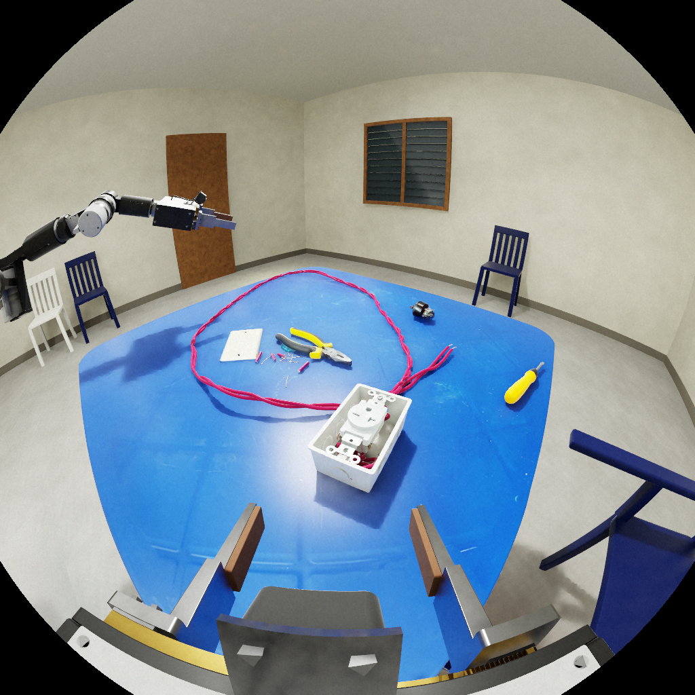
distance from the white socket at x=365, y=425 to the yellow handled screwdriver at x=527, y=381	28.2 cm
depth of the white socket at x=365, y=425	26.3 cm
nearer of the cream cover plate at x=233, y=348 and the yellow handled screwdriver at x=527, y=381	the yellow handled screwdriver
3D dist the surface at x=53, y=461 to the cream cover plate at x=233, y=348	164.1 cm
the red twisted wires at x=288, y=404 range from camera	34.1 cm
